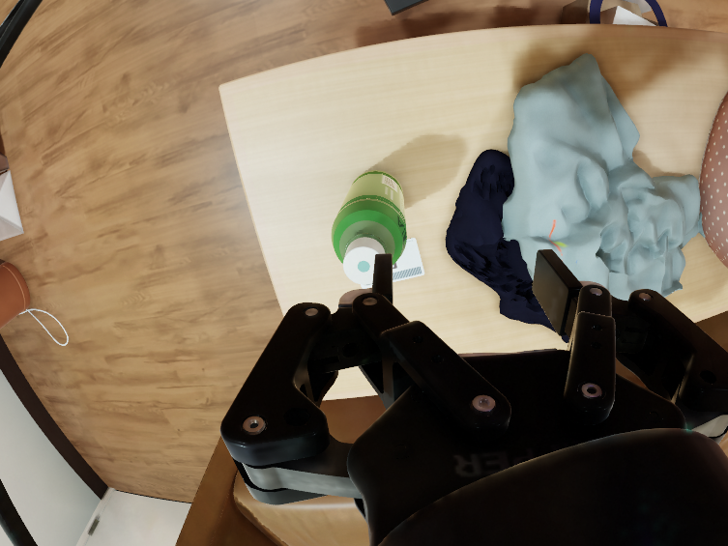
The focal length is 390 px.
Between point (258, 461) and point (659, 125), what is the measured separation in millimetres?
572

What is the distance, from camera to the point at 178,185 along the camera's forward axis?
941 mm

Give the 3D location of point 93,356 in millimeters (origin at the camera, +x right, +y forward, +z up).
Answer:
(-1062, 1256, -342)

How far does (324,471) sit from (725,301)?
0.785 metres

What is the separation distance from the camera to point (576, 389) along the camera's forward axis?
75 mm

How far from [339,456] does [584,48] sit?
0.498 m

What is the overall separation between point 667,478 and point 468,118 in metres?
0.443

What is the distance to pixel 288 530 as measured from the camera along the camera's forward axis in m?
0.815

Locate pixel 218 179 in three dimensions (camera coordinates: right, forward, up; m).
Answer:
(-0.375, 0.928, 0.232)

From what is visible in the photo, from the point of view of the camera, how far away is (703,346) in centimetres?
8.3

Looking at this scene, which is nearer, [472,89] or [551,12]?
[472,89]

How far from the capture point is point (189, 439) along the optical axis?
139.2 cm

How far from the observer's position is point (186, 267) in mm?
1045

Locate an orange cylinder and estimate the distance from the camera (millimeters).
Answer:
[2,293], 1026 millimeters

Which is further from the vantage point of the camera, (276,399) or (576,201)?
(576,201)

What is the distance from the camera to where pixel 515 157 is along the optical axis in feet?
1.286

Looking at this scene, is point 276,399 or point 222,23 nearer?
point 276,399

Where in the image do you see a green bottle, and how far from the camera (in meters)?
(383,220), 0.304 meters

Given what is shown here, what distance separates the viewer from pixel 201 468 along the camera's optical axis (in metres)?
1.480
